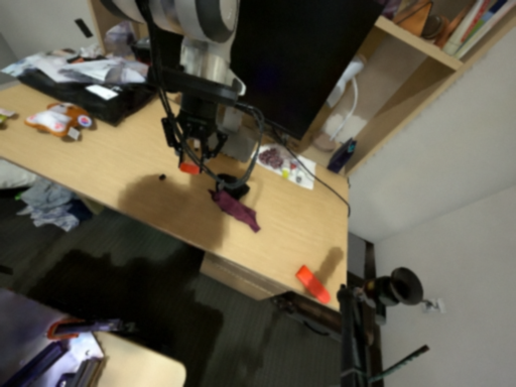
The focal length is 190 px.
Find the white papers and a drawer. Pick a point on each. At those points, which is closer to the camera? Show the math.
White papers: at (86, 75), depth: about 64.2 cm
Drawer: at (257, 294), depth: about 100.7 cm
Comparison: 64.2 < 100.7
Answer: white papers
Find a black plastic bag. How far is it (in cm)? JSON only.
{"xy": [108, 102], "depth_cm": 64.3}
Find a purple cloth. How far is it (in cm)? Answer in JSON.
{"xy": [222, 196], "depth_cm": 52.0}
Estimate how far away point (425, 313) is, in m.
1.017
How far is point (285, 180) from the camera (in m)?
0.748
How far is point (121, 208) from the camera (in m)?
0.505
